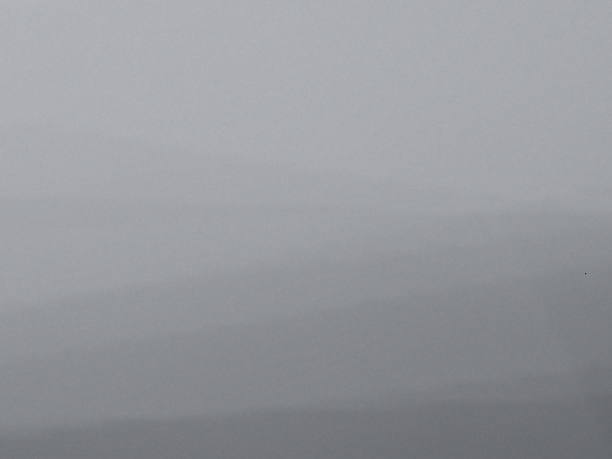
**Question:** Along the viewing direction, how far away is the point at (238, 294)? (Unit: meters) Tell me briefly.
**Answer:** 2.30 meters from the camera.

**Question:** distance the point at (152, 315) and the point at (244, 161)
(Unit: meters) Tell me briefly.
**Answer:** Close to 0.14 meters.

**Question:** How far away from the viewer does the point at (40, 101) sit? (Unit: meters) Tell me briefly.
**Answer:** About 2.16 meters.

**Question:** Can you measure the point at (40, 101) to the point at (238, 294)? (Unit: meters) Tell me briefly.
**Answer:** About 0.21 meters apart.

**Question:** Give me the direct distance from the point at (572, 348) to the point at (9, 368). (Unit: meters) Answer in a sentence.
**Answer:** I'd say 0.34 meters.

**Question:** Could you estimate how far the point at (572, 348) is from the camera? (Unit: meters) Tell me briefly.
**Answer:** 2.36 meters.

